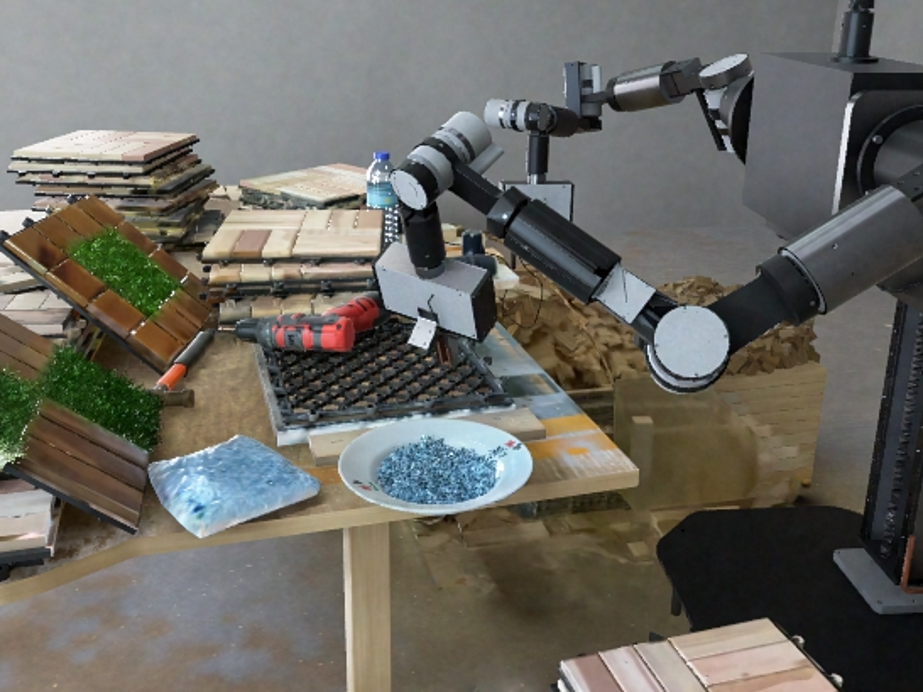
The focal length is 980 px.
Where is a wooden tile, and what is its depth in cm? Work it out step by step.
Location: (254, 236)
Opposite edges: (211, 239), (383, 239)
Apparent size = 383 - 211 = 172 px
True size ≈ 29.0 cm
Distance from the camera = focal length · true size / apparent size = 980 · 29.0 / 172 = 165.2 cm
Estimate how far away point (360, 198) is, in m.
2.007
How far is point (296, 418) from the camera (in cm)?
120.7
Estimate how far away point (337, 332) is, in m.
1.350
